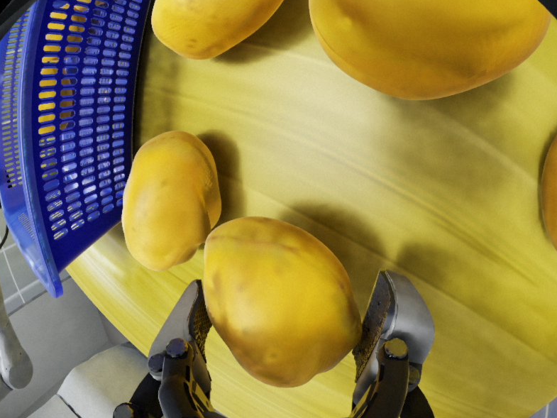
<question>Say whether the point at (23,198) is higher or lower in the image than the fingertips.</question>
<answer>higher</answer>
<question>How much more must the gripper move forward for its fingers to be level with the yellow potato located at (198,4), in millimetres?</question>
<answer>14</answer>
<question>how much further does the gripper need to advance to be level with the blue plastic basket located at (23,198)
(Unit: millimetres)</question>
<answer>103</answer>
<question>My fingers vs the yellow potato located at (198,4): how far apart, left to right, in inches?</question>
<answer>1.4 to the left</answer>
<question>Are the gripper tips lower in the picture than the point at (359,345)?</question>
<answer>no</answer>
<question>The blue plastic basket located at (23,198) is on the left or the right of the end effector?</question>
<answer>left</answer>
